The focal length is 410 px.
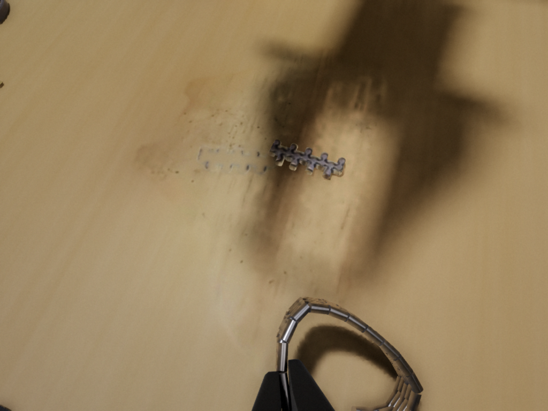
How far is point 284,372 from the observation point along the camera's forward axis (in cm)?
10.3

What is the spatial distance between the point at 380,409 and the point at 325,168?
0.091 m

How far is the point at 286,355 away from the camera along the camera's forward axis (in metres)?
0.103

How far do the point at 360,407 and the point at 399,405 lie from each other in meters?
0.012

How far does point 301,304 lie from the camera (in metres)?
0.113

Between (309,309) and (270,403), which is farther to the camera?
(309,309)

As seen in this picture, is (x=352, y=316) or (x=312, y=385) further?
(x=352, y=316)

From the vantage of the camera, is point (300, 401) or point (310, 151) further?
point (310, 151)

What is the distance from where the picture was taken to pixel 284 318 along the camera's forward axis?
0.118m

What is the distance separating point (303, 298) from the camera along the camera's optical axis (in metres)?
0.118

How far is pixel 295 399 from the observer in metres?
0.082

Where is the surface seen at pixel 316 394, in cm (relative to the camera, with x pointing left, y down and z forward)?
(-0.8, 3.8, 8.3)

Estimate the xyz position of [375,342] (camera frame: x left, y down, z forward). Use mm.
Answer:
(-28, 37, 113)

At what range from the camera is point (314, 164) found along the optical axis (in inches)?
6.81

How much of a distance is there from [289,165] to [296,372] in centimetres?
9.7

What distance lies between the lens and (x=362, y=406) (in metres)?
0.125

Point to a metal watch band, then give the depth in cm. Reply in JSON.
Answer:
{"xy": [402, 400], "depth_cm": 12.0}
